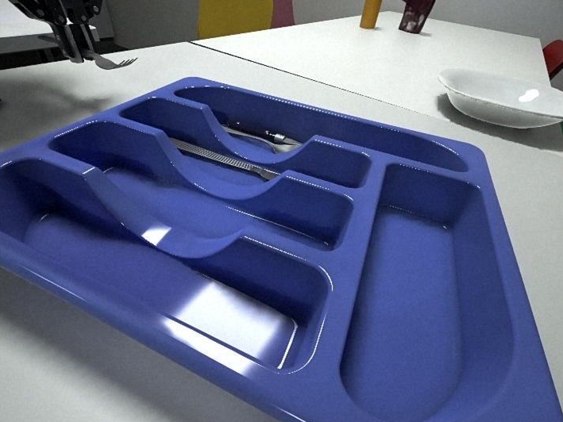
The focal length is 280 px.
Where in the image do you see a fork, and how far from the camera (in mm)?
(97, 57), 321 mm

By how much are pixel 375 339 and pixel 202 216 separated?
15.3cm

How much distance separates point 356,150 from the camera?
24.6 cm

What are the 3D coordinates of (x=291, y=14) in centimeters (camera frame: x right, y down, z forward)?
(6.9, -129.5, 181.9)

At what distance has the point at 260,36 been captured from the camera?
761mm

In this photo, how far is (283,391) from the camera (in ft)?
0.34

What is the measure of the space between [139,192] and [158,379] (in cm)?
15.7

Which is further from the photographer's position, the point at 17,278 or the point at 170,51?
the point at 170,51

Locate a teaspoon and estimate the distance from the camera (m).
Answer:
(234, 125), 0.334 m

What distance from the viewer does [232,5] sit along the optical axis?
1.47 m

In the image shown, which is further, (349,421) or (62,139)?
(62,139)

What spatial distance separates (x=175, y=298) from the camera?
0.562 feet

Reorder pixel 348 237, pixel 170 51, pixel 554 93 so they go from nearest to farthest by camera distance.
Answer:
pixel 348 237, pixel 554 93, pixel 170 51

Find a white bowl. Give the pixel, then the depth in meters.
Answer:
(534, 109), 0.479 meters

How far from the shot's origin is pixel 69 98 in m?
0.37

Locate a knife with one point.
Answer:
(240, 166)

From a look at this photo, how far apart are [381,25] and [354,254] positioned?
1311mm

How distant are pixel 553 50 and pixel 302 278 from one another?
1571 millimetres

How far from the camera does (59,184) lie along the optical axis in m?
0.20

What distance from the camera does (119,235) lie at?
0.20 m

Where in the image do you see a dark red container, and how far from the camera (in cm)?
(418, 13), 102.1 cm

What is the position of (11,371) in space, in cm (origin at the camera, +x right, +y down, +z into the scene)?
(-13.4, 8.0, 13.6)
